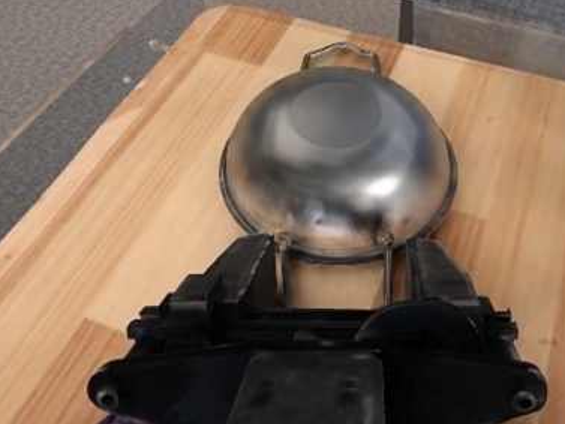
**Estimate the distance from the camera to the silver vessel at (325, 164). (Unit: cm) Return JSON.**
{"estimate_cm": 17.1}

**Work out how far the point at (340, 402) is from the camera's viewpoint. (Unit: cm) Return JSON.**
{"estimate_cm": 9.3}

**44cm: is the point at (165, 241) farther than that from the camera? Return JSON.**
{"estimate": false}

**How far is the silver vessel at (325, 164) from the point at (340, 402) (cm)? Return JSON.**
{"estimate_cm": 9.3}

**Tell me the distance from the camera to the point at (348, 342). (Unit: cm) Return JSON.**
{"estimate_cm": 11.0}

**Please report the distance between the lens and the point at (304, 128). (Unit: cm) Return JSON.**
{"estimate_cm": 17.9}

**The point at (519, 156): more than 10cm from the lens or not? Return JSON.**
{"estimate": true}

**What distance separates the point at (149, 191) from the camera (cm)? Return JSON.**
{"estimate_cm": 21.3}

